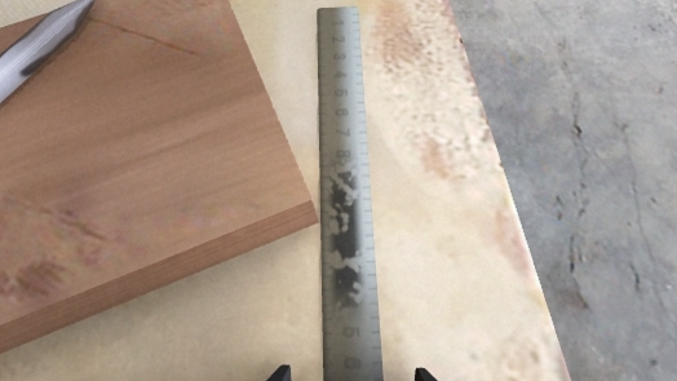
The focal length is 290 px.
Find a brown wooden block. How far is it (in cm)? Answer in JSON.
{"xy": [116, 164], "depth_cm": 9.2}
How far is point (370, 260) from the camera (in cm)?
11.1
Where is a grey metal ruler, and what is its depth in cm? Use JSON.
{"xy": [346, 158], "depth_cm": 12.3}
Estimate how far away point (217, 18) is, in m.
0.11
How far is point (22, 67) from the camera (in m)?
0.10
